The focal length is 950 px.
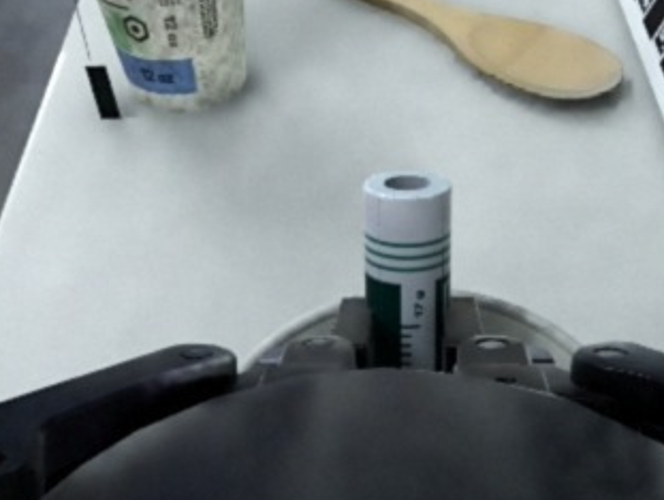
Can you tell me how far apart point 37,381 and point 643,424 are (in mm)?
272

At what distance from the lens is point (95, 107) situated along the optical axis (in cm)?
48.9

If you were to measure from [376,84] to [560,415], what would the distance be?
438 millimetres

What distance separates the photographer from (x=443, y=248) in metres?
0.182

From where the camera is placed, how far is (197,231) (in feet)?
1.377

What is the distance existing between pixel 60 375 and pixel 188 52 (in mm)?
166

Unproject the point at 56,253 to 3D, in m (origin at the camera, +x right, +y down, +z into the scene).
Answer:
(-0.116, 0.000, 0.416)

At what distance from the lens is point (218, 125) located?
18.62 inches

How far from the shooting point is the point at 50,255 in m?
0.415

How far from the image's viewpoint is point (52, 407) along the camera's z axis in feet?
0.432

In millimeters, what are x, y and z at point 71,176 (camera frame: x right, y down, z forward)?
(-120, -35, 451)

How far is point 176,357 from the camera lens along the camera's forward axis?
0.152 m

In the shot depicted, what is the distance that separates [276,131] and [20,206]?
121mm

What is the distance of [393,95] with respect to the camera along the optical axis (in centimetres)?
48.2
